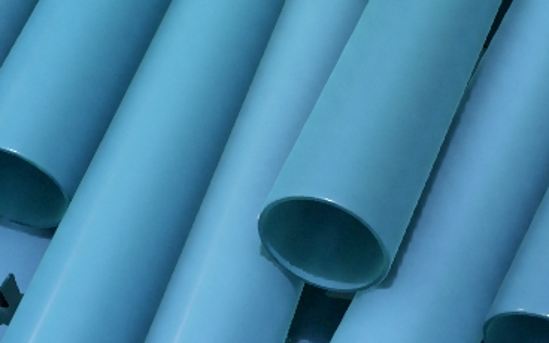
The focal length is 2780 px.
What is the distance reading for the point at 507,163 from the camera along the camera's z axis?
0.44 metres

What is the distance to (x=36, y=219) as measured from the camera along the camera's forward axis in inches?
18.14

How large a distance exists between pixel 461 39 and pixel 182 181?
0.165 ft

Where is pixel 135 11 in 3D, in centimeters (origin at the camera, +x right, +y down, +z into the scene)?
(-2.3, -2.7, 46.5)

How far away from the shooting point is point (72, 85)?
0.45 m

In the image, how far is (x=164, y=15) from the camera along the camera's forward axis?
1.539ft

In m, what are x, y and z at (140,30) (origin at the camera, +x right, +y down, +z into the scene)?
(-0.022, -0.024, 0.465)

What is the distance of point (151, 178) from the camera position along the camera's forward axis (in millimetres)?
443

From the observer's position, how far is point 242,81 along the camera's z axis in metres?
0.46

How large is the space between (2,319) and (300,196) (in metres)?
0.08

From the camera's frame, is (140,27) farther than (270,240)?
Yes

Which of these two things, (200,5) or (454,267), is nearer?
(454,267)

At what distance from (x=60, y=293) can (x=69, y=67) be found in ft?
0.14

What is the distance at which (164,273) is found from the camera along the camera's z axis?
440 millimetres

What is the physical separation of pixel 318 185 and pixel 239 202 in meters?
0.02

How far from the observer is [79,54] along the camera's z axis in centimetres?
45.6

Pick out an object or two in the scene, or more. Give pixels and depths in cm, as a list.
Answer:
- long blue tube (346, 200): 41.9 cm
